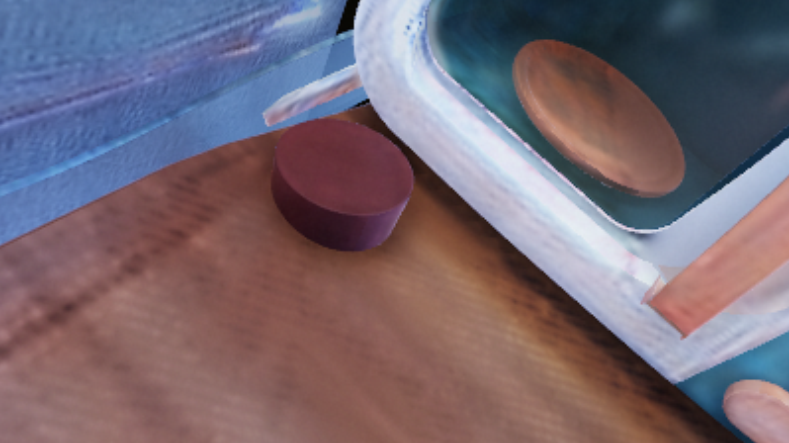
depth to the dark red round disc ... 158 mm
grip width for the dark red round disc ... 41 mm
